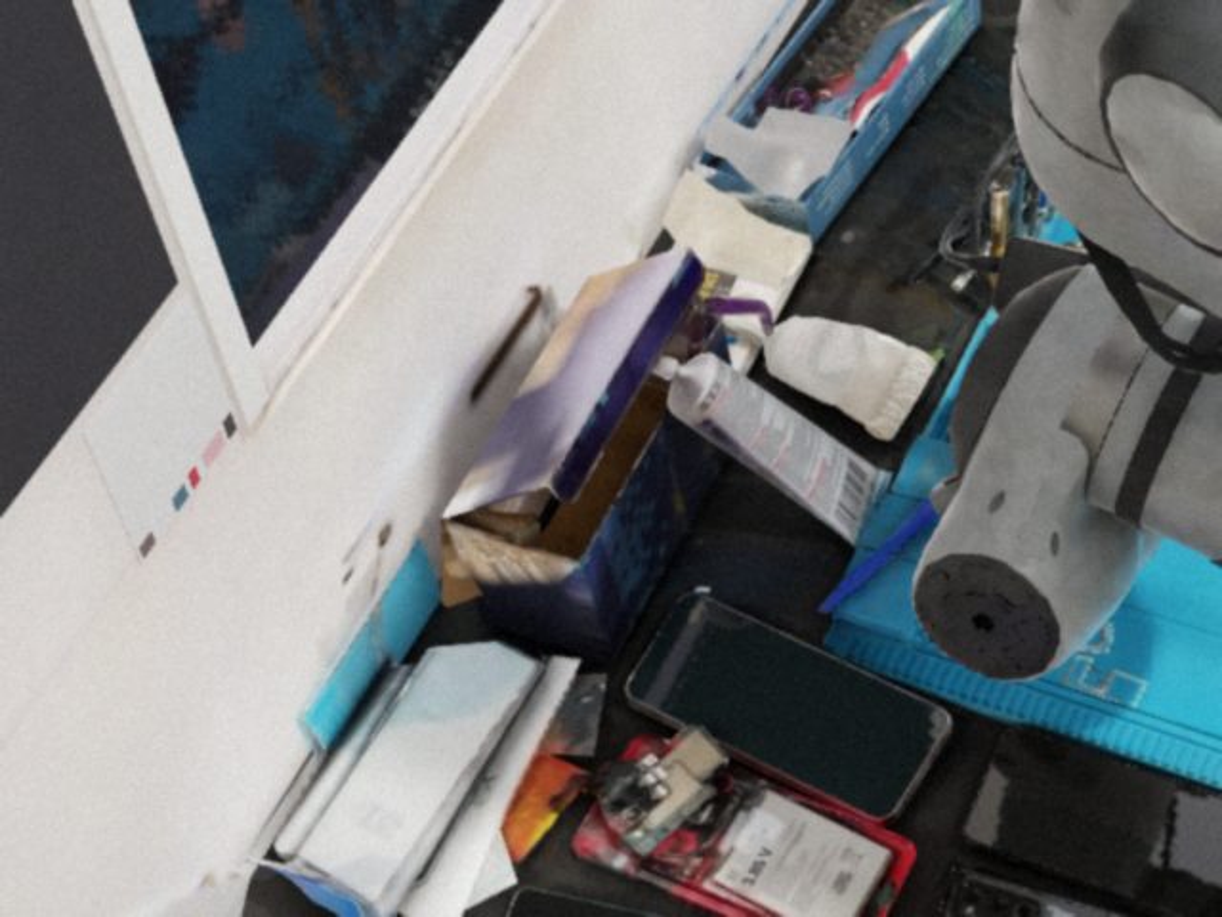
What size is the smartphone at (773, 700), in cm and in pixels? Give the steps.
True size ≈ 16.5 cm
Endpoints: (652, 640), (923, 776)
Apparent size = √((923 - 652)² + (776 - 640)²) = 303 px
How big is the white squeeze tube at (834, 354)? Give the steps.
True size ≈ 8.7 cm
Endpoints: (781, 322), (914, 403)
Apparent size = √((914 - 781)² + (403 - 322)²) = 156 px
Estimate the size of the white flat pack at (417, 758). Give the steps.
True size ≈ 15.3 cm
Endpoints: (336, 880), (496, 642)
Apparent size = √((496 - 336)² + (880 - 642)²) = 287 px
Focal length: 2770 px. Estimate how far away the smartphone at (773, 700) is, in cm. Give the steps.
Depth = focal length × true size / apparent size = 2770 × 16.5 / 303 = 150.8 cm
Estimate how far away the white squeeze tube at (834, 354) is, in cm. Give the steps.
Depth = focal length × true size / apparent size = 2770 × 8.7 / 156 = 154.5 cm
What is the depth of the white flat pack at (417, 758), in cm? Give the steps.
Depth = focal length × true size / apparent size = 2770 × 15.3 / 287 = 147.7 cm
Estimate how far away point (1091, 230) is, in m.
1.02
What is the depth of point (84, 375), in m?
1.15
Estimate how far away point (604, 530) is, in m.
1.42
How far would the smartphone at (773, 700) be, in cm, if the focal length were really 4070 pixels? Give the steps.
Depth = focal length × true size / apparent size = 4070 × 16.5 / 303 = 221.6 cm
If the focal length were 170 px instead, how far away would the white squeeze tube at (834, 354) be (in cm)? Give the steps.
Depth = focal length × true size / apparent size = 170 × 8.7 / 156 = 9.5 cm
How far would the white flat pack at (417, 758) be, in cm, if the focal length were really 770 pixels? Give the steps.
Depth = focal length × true size / apparent size = 770 × 15.3 / 287 = 41.0 cm
